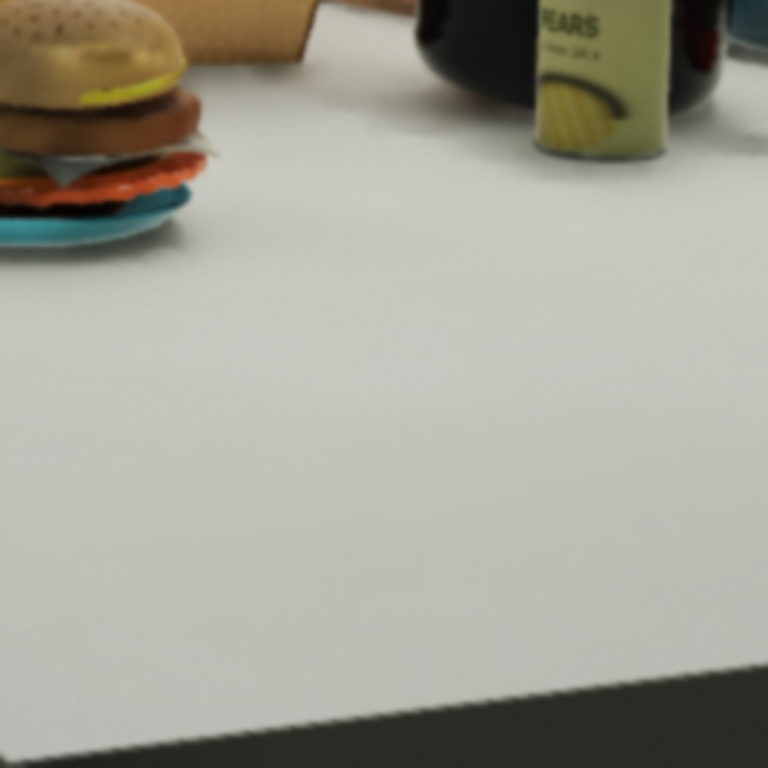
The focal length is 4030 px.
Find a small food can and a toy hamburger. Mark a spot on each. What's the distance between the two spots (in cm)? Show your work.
Small food can: at (629, 50), depth ≈ 130.3 cm
Toy hamburger: at (58, 116), depth ≈ 116.7 cm
Offset in the image plane ≈ 19.1 cm
Depth offset = 130.3 - 116.7 = 13.6 cm
Total distance = sqrt(offset in the image plane^2 + depth offset^2) = sqrt(19.1^2 + 13.6^2) = 23.4 cm
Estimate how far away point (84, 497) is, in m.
0.918
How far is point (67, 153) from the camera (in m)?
1.168
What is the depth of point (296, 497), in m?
0.920
